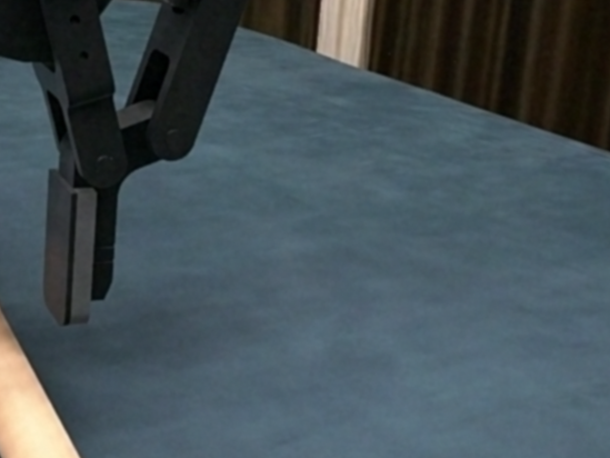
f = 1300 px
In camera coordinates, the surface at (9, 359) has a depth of 0.33 m.
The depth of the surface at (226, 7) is 0.32 m.
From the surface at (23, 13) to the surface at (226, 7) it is 0.05 m.
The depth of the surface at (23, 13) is 0.30 m.
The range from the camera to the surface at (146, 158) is 0.33 m.
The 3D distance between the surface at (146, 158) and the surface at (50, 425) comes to 0.07 m.
